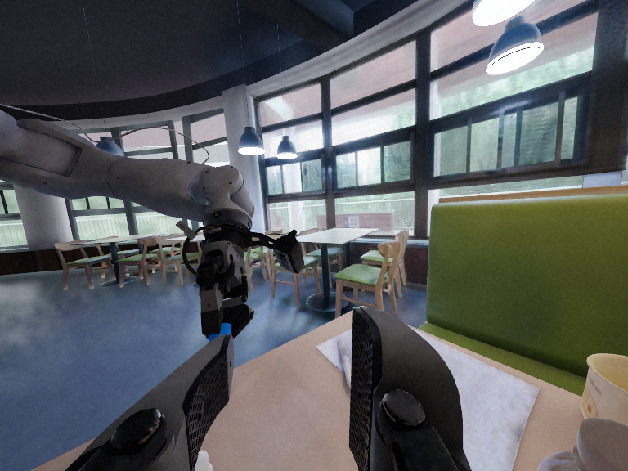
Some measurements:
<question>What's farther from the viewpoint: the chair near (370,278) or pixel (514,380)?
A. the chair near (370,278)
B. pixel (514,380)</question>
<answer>A. the chair near (370,278)</answer>
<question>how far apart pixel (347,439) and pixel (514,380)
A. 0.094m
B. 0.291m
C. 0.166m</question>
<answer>B. 0.291m</answer>
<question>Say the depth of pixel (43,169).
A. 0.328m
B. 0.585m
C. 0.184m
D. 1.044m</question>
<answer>A. 0.328m</answer>
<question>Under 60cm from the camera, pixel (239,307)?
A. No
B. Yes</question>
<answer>B. Yes</answer>
